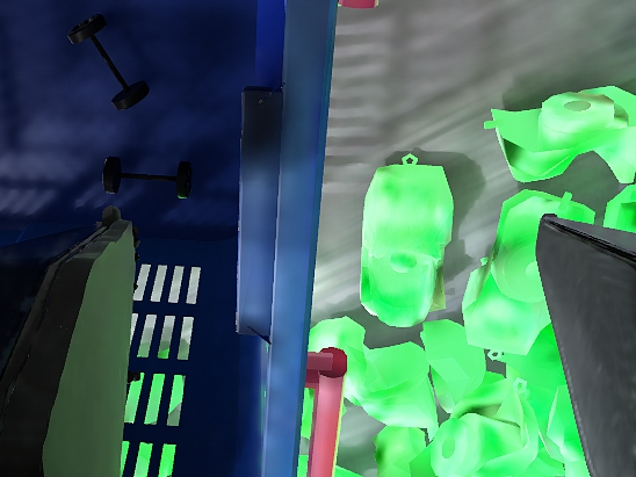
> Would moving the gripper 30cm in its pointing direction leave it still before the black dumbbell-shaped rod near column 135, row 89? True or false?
False
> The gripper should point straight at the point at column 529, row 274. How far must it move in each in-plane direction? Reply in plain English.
That's 7.9cm right and 9.4cm down.
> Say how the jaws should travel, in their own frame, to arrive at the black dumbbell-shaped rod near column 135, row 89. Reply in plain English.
Go 4.9cm left, 3.4cm down and 14.3cm forward.
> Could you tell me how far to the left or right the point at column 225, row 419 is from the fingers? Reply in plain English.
2.0cm left.
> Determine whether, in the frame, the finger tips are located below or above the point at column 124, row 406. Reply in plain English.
The finger tips appear above the point at column 124, row 406 in the frame.
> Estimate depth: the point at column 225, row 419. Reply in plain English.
21.7cm or so.
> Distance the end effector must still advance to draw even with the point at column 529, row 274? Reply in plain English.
Roughly 12.8cm ahead of the tips.
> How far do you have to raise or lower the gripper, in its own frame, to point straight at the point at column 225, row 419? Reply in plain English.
Shift 10.2cm down.
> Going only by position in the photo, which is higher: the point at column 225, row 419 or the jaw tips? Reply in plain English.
In the photo, the jaw tips appear higher than the point at column 225, row 419.
